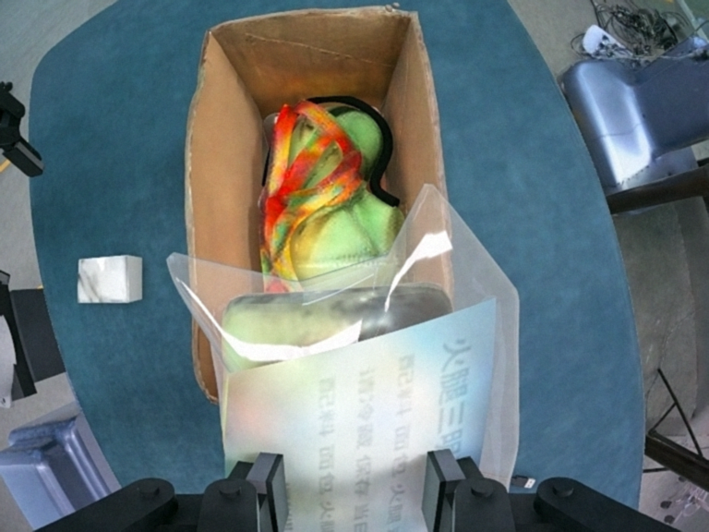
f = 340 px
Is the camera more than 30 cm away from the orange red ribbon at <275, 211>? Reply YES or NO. NO
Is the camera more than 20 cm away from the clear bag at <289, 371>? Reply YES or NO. NO
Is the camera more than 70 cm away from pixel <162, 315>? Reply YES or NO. NO
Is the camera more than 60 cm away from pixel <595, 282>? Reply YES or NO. NO
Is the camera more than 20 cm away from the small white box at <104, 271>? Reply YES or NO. YES
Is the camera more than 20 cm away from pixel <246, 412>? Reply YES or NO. NO
